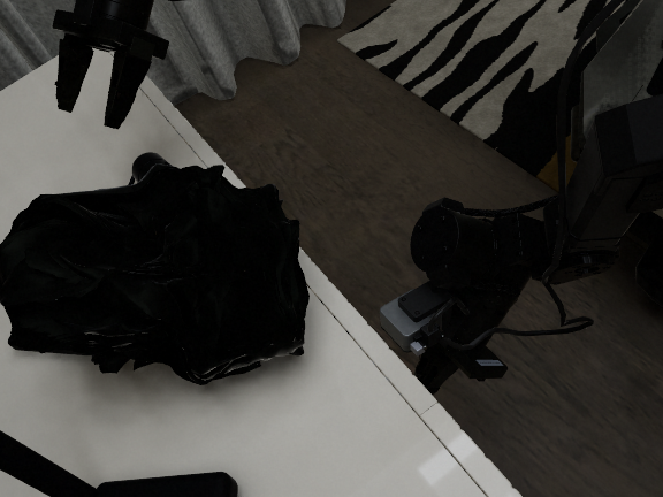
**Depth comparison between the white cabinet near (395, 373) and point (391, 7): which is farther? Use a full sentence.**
Between the white cabinet near (395, 373) and point (391, 7), the greater distance from the camera belongs to point (391, 7).

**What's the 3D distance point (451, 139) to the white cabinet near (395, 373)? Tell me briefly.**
Point (451, 139) and the white cabinet near (395, 373) are 31.7 in apart.

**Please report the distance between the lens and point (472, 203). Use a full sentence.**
From where the picture was taken, point (472, 203) is about 44.1 in away.

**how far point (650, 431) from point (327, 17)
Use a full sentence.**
Taking depth into account, point (650, 431) and point (327, 17) are 42.6 in apart.

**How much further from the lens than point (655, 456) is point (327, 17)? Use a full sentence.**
The offset in depth of point (327, 17) relative to point (655, 456) is 27.9 in.

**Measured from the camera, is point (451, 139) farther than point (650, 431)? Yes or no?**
yes

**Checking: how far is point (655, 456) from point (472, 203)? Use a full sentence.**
A string stretched from point (655, 456) to point (472, 203) would measure 18.6 in.

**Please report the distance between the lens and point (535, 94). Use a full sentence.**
Relative to the camera, point (535, 94) sits at a depth of 47.9 in.

